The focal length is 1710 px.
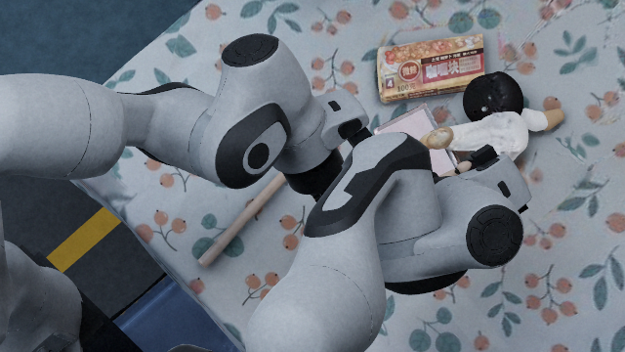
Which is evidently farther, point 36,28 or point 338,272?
point 36,28

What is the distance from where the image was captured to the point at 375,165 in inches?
73.48

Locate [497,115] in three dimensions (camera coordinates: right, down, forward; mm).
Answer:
(254, -82, 2337)

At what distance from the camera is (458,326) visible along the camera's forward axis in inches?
91.73

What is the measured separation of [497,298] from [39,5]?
2.675 feet

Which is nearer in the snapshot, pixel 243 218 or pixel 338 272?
pixel 338 272

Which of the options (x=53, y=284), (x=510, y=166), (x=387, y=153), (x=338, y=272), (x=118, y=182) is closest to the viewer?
(x=338, y=272)

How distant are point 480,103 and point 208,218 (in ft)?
1.372

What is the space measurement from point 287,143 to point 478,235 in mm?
265

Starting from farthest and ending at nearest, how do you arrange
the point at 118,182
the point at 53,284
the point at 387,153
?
the point at 118,182, the point at 53,284, the point at 387,153

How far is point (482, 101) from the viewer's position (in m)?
2.344

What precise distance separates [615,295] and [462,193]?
1.518 feet

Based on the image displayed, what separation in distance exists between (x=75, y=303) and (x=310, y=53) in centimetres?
49.4

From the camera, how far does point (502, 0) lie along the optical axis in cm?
246.8

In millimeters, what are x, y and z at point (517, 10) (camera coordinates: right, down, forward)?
(295, -239, 2460)

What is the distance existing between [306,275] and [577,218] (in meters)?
0.770

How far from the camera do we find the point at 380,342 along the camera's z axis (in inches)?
91.96

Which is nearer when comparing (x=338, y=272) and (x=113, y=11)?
(x=338, y=272)

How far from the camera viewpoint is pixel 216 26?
8.228 ft

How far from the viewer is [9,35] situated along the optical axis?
2.544 m

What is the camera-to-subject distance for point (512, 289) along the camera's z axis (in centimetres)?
233.7

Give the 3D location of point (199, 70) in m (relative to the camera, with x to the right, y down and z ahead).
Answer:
(-0.165, -0.153, 2.490)

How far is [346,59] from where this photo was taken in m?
2.468
